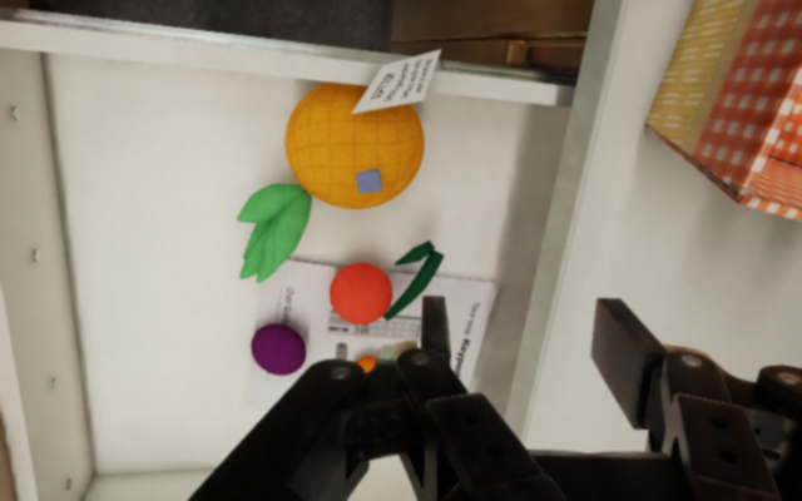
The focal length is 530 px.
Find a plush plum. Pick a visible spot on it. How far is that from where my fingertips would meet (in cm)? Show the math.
Where the fingertips would meet: at (515, 322), depth ~ 17.0 cm
Plush plum: at (288, 355), depth ~ 43.4 cm
Ahead = object depth - fingertip depth = 43.4 - 17.0 = 26.4 cm
Right of the fingertips ~ -13.0 cm
Down from the fingertips ~ 6.3 cm
Straight-line distance = sqrt(ahead**2 + right**2 + down**2) = sqrt(26.4**2 + (-13.0)**2 + 6.3**2) = 30.1 cm
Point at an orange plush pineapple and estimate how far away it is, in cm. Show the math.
Position in the image: (366, 154)
Edges: (300, 101), (368, 207)
Span in the image = sqrt((368 - 300)**2 + (207 - 101)**2) = 126 px
True span ~ 8.5 cm
Depth = focal length * true span / span in the image = 530 * 8.5 / 126 = 35.8 cm
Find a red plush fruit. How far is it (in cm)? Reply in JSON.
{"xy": [371, 301], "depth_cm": 41.8}
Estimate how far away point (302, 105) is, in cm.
35.0
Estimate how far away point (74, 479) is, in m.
0.440
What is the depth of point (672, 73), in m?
0.273
